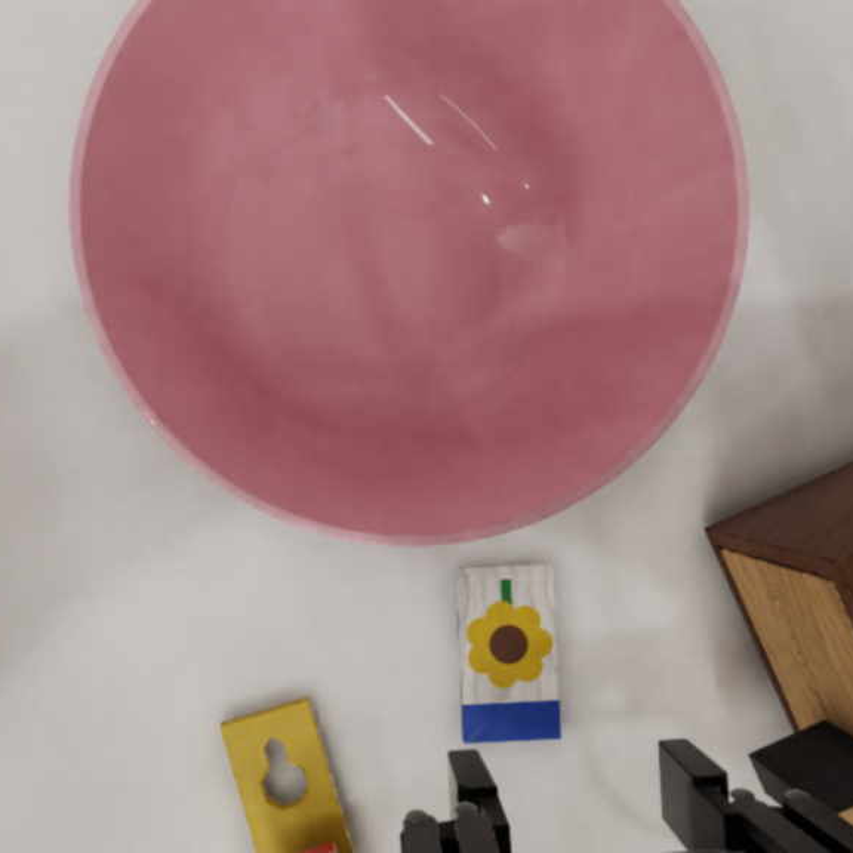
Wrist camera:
Quick check: width of the sunflower card at (524, 634)?
Looks like 3.0 cm.

longest dimension the sunflower card at (524, 634)
Estimated 5.4 cm.

